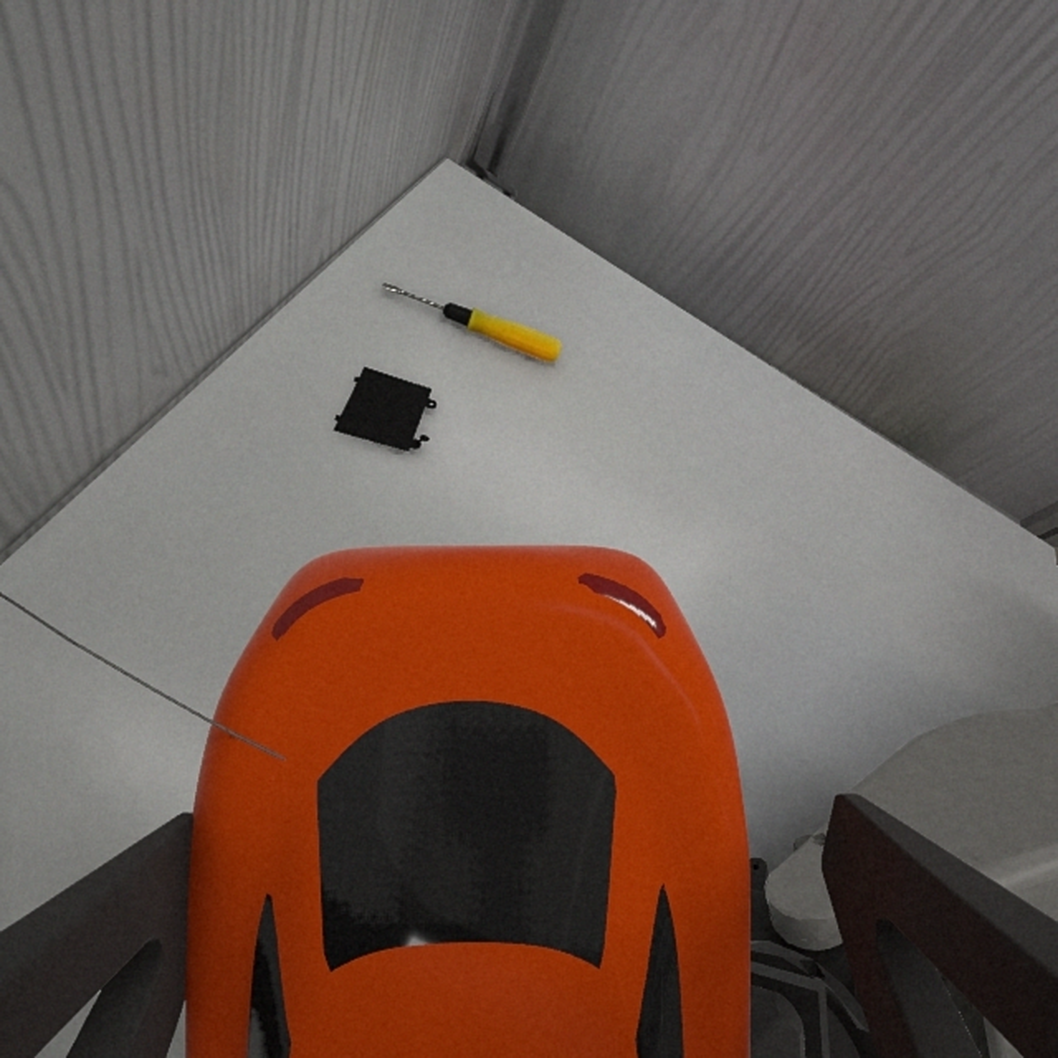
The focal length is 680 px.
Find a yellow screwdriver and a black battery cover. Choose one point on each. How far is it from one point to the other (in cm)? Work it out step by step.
Yellow screwdriver: at (511, 339), depth: about 49.9 cm
Black battery cover: at (400, 400), depth: about 44.1 cm
Gap across the image: about 9.0 cm
Depth gap = 49.9 - 44.1 = 5.8 cm
Distance = sqrt(gap across the image^2 + depth gap^2) = sqrt(9.0^2 + 5.8^2) = 10.7 cm
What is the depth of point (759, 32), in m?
0.518
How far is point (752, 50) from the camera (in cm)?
52.7
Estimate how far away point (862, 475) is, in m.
0.606
